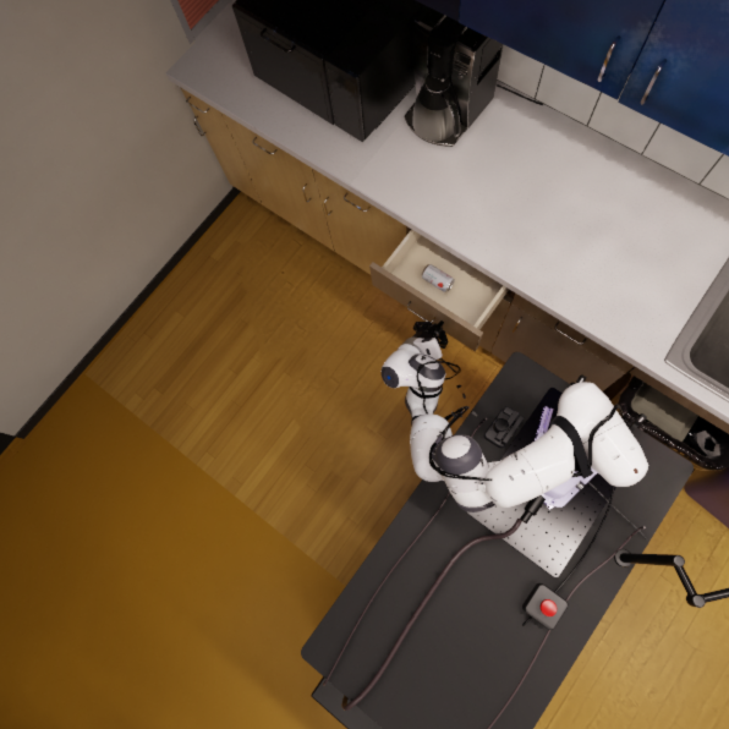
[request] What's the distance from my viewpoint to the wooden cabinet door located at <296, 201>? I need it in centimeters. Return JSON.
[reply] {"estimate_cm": 255}
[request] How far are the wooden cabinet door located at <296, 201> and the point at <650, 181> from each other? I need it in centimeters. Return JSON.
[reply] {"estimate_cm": 137}
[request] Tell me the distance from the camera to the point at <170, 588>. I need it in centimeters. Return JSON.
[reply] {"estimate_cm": 252}
